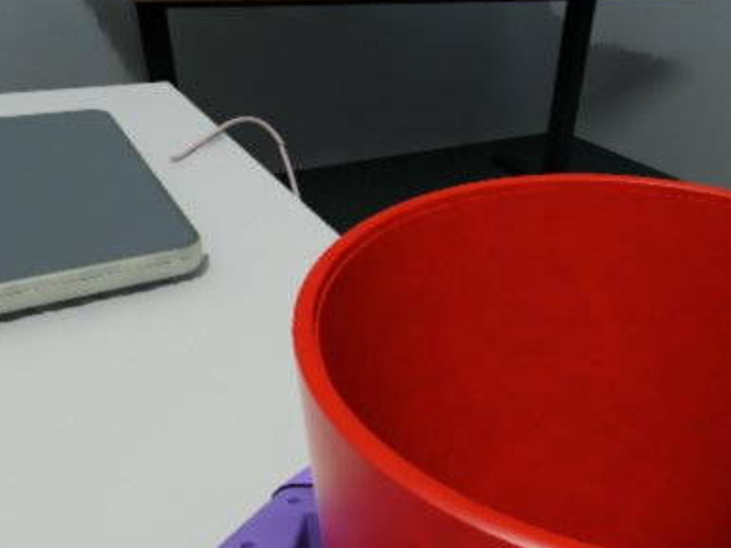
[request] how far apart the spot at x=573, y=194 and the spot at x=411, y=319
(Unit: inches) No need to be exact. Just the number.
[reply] 1
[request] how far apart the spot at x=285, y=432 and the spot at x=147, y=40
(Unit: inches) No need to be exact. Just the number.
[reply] 59
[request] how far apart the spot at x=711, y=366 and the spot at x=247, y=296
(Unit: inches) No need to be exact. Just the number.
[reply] 8
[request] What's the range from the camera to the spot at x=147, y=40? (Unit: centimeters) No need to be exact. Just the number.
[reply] 150
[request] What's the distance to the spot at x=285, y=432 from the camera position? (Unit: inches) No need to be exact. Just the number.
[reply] 8
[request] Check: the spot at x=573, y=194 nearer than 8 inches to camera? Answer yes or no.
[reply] Yes.
